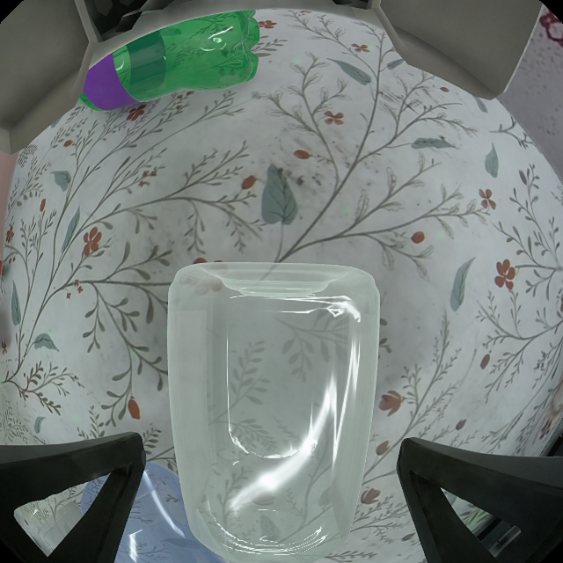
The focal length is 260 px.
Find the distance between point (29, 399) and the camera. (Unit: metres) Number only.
0.109
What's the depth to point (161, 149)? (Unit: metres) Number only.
0.126
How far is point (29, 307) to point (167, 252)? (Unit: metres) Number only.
0.117
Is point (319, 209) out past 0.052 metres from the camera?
Yes.
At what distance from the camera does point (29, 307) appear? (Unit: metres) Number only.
0.117
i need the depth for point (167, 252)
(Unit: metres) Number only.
0.118
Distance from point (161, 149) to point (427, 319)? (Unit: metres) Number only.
0.167
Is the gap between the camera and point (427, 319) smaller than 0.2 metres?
Yes.
